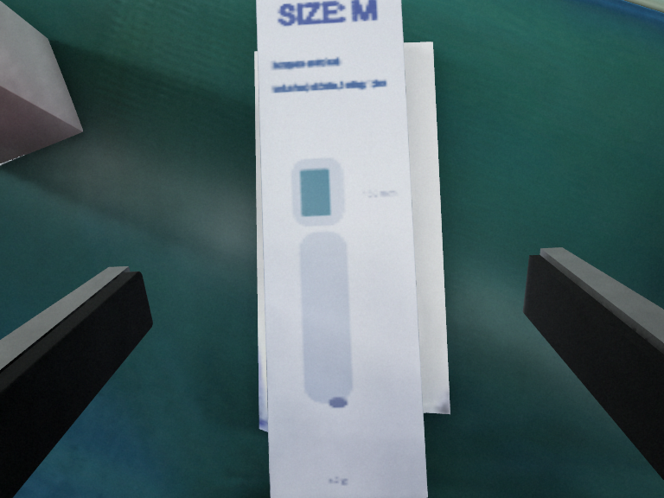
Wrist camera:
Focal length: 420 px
**Question:** What's the depth of the point at 41,59 in this frame?
**Answer:** Depth: 0.185 metres.

**Question:** What is the range offset of the point at 56,224 behind the point at 577,319?
**Answer:** Looks like 0.129 metres.

**Question:** What's the camera's distance to the point at 133,187?
**Answer:** Estimated at 0.192 metres.

**Question:** How much distance separates the camera from the point at 555,83?
**Answer:** Its depth is about 0.188 metres.

**Question:** What's the distance to the point at 56,165 from the camera position?
**Answer:** 0.195 metres from the camera.

**Question:** I'd like the distance from the camera to the point at 105,429.
**Answer:** I'd estimate 0.185 metres.

**Question:** Measure how far the point at 555,83 and the point at 41,59 are from each other.
**Answer:** Around 0.227 metres, point to point.

**Question:** In the actual world, the point at 133,187 is how far from the point at 105,429?
**Answer:** My estimate is 0.108 metres.

